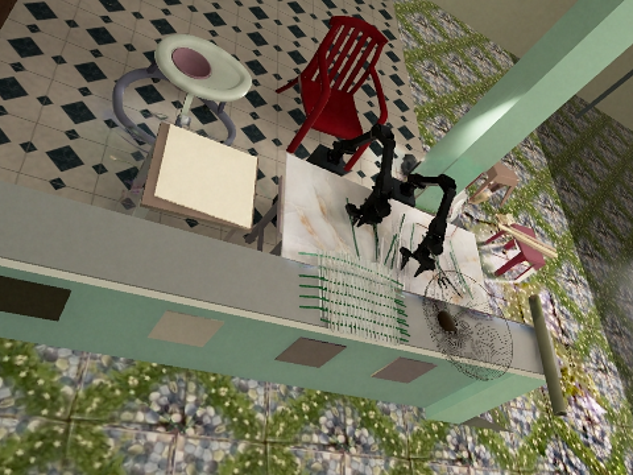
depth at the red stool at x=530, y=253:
13.1ft.
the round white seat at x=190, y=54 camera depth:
9.8ft.
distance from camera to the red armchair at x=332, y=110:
11.5ft.
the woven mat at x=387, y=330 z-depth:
7.3ft.
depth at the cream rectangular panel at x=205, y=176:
7.9ft.
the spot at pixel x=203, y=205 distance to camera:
7.6ft.
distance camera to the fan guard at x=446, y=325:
7.9ft.
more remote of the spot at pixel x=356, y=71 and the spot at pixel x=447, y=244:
The spot at pixel x=356, y=71.
